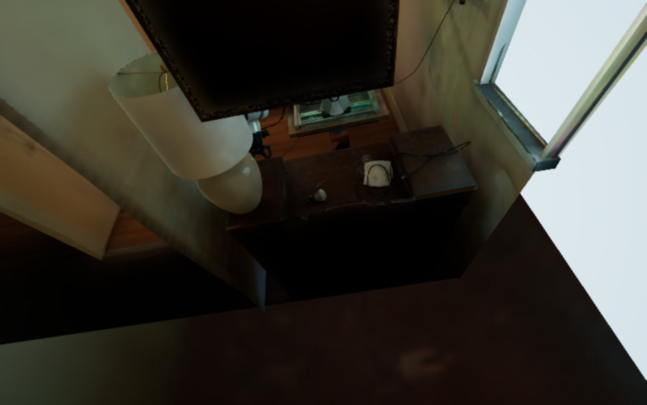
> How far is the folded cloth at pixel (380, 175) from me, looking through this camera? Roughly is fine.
1.3 meters
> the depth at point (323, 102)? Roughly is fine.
1.5 meters
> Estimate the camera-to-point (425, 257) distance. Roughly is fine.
1.6 meters
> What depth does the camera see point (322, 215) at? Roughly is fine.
1.1 meters
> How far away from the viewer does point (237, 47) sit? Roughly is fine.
0.5 meters
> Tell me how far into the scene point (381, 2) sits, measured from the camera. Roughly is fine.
0.5 meters
